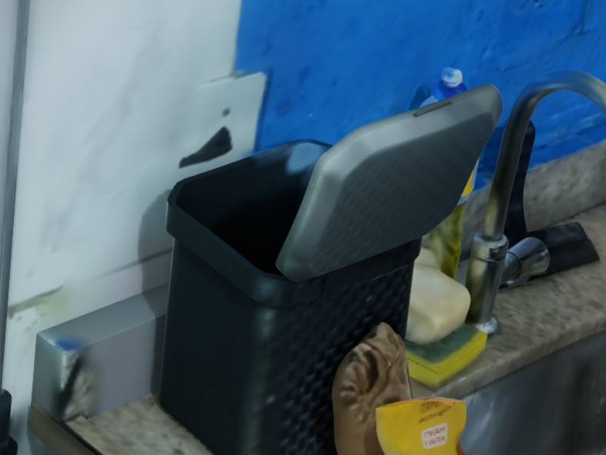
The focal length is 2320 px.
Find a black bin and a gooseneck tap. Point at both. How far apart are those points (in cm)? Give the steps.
Black bin: at (289, 264), depth ≈ 170.5 cm
Gooseneck tap: at (512, 140), depth ≈ 195.5 cm
Gap across the image ≈ 22.3 cm
Depth gap = 195.5 - 170.5 = 25.0 cm
Distance = √(gap across the image² + depth gap²) = √(22.3² + 25.0²) = 33.5 cm
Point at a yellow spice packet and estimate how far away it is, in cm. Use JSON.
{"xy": [434, 438], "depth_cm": 178.4}
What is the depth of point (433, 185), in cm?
173.3
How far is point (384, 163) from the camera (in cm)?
165.6
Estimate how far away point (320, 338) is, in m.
1.80
